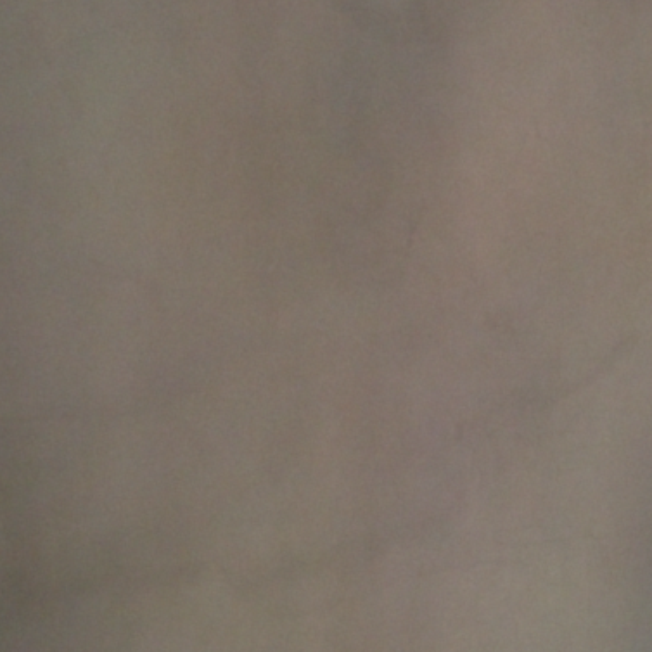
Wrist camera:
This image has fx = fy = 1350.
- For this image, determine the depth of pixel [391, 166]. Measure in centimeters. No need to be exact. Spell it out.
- thirty-six centimetres
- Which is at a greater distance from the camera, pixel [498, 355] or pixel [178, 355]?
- pixel [498, 355]
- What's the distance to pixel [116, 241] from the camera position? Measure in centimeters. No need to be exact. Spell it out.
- thirty centimetres
